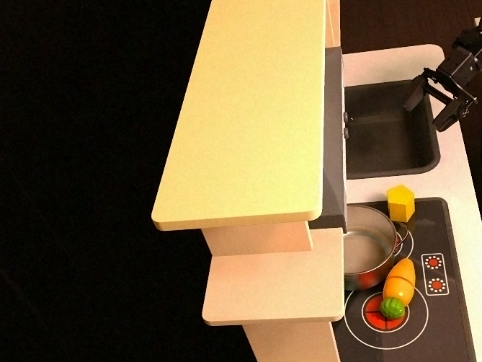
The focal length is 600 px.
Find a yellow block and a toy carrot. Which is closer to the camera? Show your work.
Yellow block: pixel (398, 209), depth ≈ 86.9 cm
Toy carrot: pixel (405, 273), depth ≈ 78.0 cm
Depths: 78.0 < 86.9
Answer: toy carrot
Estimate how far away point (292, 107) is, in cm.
48.8
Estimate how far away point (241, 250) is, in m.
0.560
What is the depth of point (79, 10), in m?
1.830
